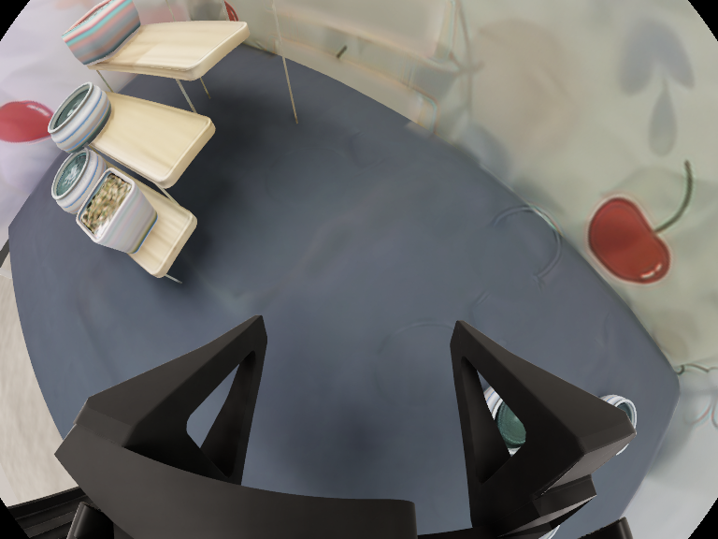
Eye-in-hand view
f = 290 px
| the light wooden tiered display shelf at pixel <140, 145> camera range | 157 millimeters. |
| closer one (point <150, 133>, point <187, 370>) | Point <187, 370>. |
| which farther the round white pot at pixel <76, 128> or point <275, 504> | The round white pot at pixel <76, 128>. |
